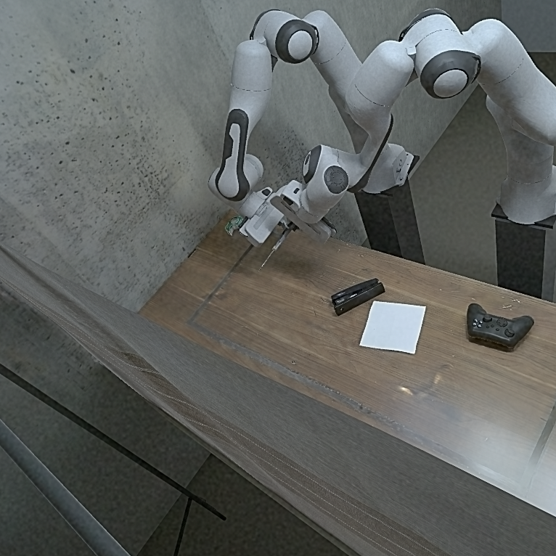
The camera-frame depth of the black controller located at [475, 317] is 1.22 m.
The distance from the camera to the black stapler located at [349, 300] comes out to 1.40 m.
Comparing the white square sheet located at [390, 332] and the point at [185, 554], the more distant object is the point at [185, 554].
